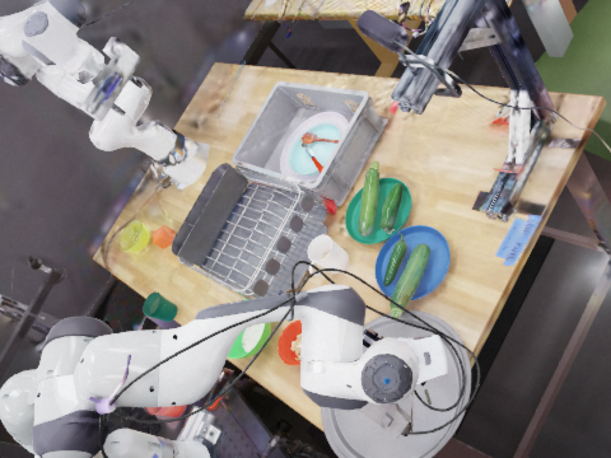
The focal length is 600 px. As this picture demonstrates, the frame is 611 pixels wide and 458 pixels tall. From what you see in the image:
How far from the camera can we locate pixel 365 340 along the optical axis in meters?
1.087

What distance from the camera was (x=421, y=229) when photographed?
1.383 m

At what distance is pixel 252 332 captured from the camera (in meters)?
1.554

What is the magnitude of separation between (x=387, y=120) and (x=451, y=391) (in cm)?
75.9

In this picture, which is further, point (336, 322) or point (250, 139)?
point (250, 139)

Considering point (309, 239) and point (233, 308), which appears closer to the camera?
point (233, 308)

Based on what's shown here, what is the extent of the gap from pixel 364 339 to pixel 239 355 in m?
0.519

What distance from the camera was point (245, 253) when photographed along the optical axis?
1.681 meters

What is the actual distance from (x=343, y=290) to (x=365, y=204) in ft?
1.976

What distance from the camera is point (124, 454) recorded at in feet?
3.894

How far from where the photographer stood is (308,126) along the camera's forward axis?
5.838 ft

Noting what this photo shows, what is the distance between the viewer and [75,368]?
85.7 centimetres

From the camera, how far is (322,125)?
1764mm

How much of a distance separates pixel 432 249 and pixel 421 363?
439mm

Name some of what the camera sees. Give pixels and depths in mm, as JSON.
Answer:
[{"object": "round dish", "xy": [326, 127], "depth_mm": 1756}, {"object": "grey storage bin", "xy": [284, 106], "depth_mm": 1847}, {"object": "long green vegetable", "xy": [416, 266], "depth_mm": 1304}, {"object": "white mug", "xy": [327, 244], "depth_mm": 1496}, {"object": "large green vegetable", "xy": [371, 200], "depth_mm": 1475}]

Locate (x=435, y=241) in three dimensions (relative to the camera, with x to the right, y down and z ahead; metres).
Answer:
(0.295, 0.027, 1.356)

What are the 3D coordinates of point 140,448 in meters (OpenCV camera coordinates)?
(-0.342, 0.456, 1.226)

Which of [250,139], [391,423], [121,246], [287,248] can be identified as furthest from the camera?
[121,246]
